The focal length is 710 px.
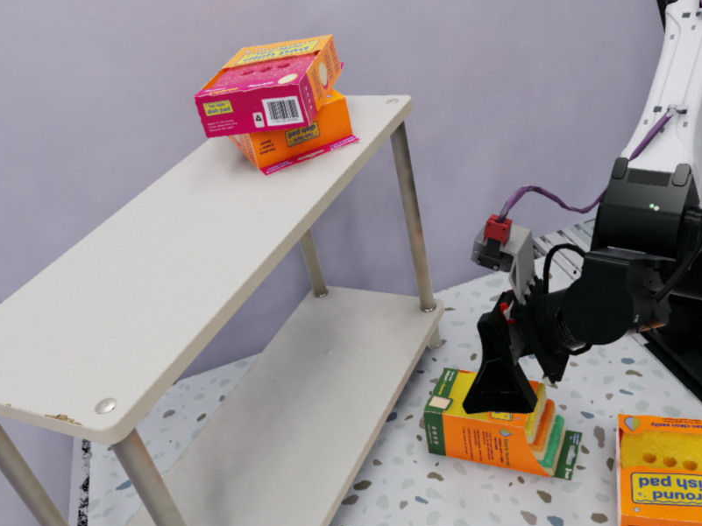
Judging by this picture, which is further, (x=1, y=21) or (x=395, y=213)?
(x=395, y=213)

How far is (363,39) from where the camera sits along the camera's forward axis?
0.89 m

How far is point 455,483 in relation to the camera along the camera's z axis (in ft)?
2.53

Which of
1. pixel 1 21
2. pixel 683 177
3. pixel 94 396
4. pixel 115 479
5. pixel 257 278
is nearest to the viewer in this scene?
pixel 94 396

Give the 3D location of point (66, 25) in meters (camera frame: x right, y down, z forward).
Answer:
(-0.312, -0.260, 0.795)

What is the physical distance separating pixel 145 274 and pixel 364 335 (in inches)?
15.19

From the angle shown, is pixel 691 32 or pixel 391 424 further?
pixel 391 424

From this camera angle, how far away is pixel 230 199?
65.6cm

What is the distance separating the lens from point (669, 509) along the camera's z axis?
0.65 m

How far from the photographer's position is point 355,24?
88.0 cm

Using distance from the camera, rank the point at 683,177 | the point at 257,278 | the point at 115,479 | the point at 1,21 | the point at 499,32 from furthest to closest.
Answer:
the point at 499,32 > the point at 115,479 > the point at 1,21 > the point at 683,177 > the point at 257,278

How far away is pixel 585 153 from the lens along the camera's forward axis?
1.07 metres

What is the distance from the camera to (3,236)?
889mm

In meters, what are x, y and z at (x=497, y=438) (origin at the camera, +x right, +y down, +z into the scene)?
(0.156, 0.187, 0.751)

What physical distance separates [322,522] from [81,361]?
0.31 metres

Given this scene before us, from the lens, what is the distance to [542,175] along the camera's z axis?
106.6cm

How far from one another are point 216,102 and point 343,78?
0.935 feet

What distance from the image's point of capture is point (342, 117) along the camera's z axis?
0.71m

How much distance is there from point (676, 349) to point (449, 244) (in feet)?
1.20

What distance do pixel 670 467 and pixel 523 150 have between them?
0.51 meters

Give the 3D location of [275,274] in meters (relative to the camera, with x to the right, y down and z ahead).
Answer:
(-0.107, 0.017, 1.022)

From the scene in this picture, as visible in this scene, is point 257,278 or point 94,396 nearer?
point 94,396

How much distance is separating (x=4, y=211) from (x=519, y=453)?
666 millimetres
